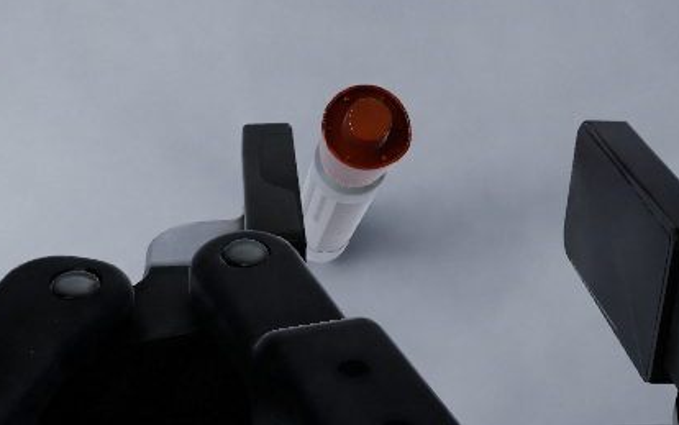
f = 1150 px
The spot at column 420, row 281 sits 13.8 in from the camera.
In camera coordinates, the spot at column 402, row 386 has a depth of 3.8 in.
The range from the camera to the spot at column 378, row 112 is 9.2 in.
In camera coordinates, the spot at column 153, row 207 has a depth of 13.6 in.
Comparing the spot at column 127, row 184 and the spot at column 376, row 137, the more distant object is the spot at column 127, row 184.
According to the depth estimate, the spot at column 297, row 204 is 5.6 in from the camera.
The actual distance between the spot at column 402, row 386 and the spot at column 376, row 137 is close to 5.4 in.
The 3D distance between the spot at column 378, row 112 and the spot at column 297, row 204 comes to 3.7 in.
